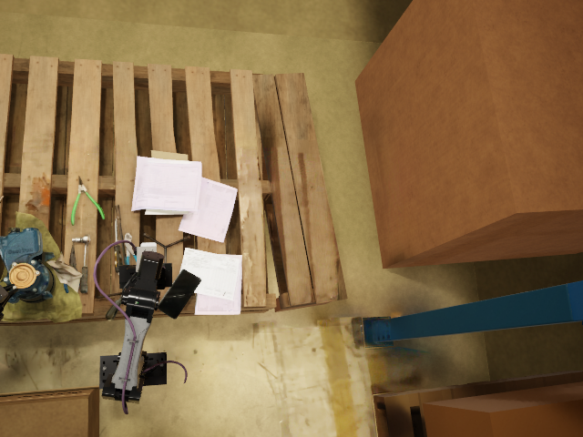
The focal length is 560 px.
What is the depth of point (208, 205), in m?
2.029
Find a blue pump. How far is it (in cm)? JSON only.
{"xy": [10, 246], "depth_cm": 165.4}
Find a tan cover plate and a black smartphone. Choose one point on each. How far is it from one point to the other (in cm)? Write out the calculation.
Tan cover plate: at (25, 270), depth ≈ 164.9 cm
Black smartphone: at (186, 279), depth ≈ 193.5 cm
Difference in the image plane ≈ 42.6 cm
Depth difference = 193.5 − 164.9 = 28.6 cm
Straight-line distance = √(difference in the image plane² + depth difference²) = √(42.6² + 28.6²) = 51.3 cm
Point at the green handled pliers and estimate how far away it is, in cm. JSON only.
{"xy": [81, 189], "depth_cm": 192.8}
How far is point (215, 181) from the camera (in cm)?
205.7
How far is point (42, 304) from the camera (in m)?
1.812
